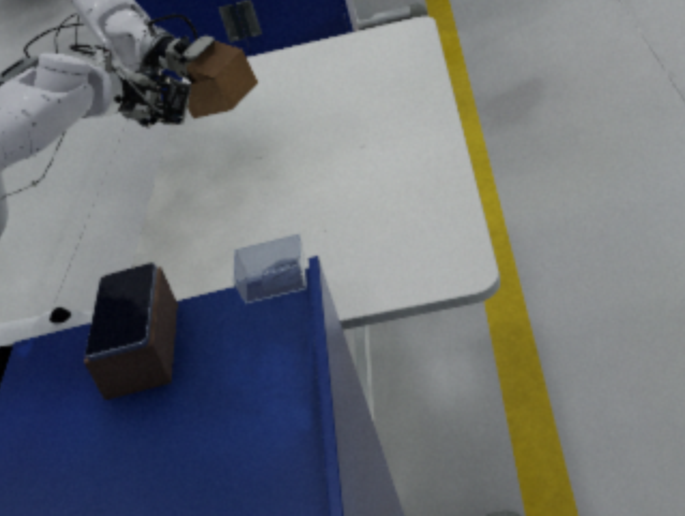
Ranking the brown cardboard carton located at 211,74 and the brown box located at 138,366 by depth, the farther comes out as the brown cardboard carton.
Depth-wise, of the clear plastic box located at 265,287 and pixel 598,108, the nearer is the clear plastic box located at 265,287.
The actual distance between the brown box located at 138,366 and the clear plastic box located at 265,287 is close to 0.19m.
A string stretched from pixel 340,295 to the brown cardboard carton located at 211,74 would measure 0.51m.
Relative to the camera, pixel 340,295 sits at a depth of 1.40m.
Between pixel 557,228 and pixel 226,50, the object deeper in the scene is pixel 557,228.
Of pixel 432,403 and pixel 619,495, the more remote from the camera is pixel 432,403.
